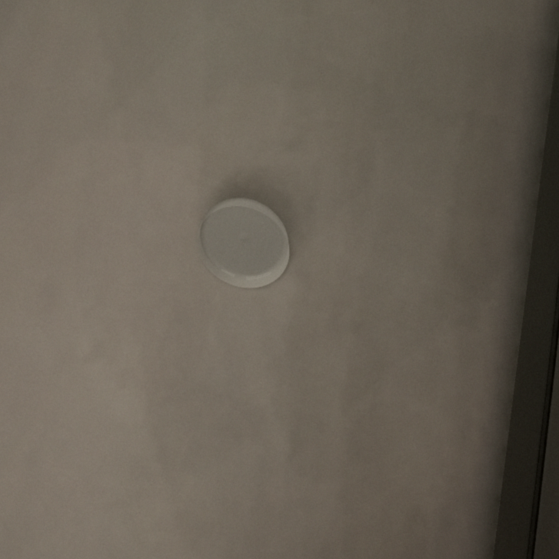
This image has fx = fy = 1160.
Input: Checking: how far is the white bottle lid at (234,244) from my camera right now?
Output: 353 millimeters
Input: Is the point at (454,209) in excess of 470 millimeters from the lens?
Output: no
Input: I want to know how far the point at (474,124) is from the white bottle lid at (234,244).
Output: 93 millimeters
